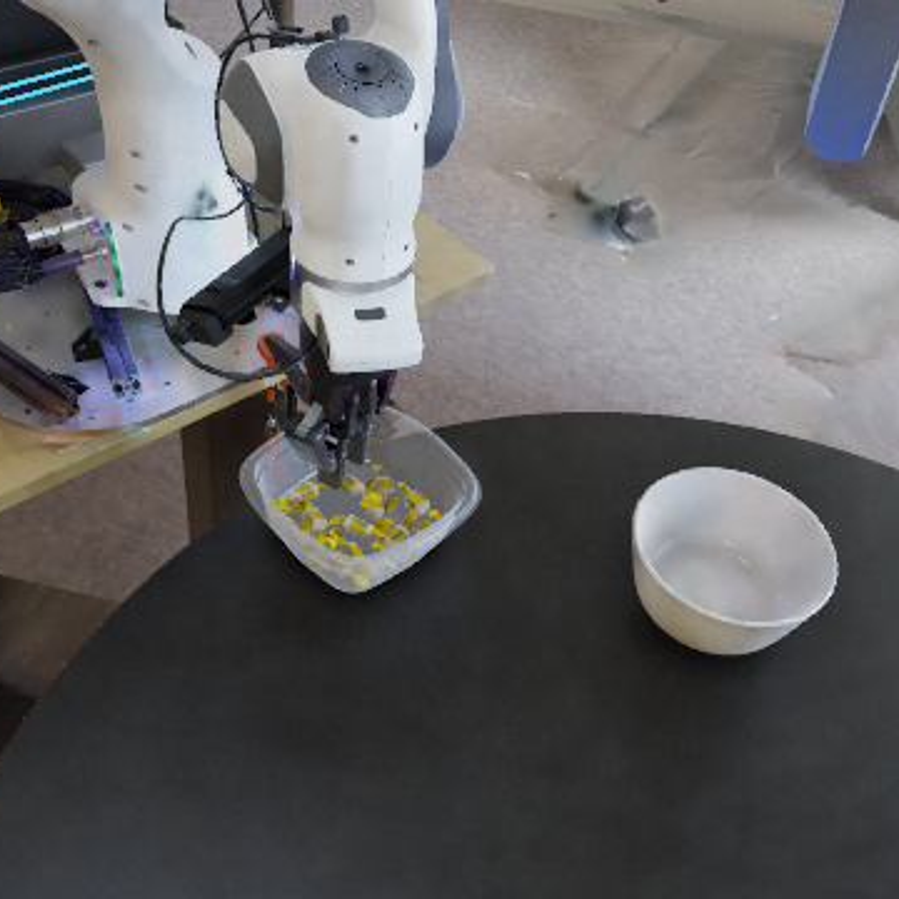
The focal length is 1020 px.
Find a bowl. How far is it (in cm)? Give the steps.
Position in the image: (722, 598)
Opposite edges: (634, 560), (835, 560)
Span in the image = 835 - 634 = 201 px
True span: about 16.3 cm
Distance from the camera = focal length * true span / span in the image = 1020 * 16.3 / 201 = 82.7 cm
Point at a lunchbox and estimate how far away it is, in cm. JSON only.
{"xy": [268, 465], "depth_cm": 85.1}
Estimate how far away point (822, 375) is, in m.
2.280
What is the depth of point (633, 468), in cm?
95.6
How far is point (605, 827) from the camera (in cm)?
70.5
